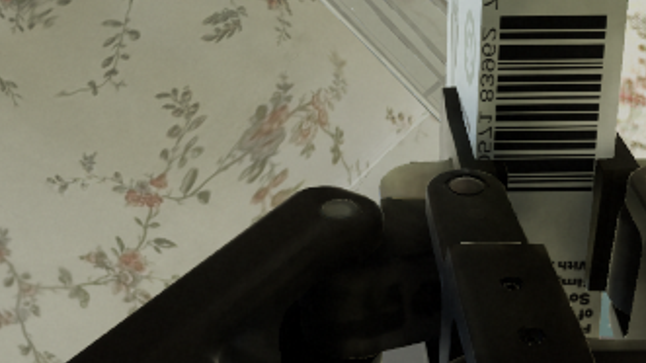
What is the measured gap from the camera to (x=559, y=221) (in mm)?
140

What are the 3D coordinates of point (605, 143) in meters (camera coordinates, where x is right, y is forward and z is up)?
(0.044, 0.135, 0.006)

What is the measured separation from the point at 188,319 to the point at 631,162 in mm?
73

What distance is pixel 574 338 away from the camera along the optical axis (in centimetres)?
8.8

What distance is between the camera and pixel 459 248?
4.00 inches

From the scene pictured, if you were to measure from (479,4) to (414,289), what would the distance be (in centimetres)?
4.3

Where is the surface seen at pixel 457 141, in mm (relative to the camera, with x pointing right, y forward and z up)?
(22, 142, 6)

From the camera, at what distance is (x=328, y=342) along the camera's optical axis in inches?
4.81

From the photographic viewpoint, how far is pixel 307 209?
0.12 m

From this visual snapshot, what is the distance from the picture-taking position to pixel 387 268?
0.12 m

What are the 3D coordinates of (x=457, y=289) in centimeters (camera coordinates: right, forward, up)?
(1.5, 9.6, -1.2)

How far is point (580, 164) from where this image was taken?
0.446 ft

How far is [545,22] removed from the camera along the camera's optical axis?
0.13m

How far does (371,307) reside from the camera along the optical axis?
11.9 centimetres
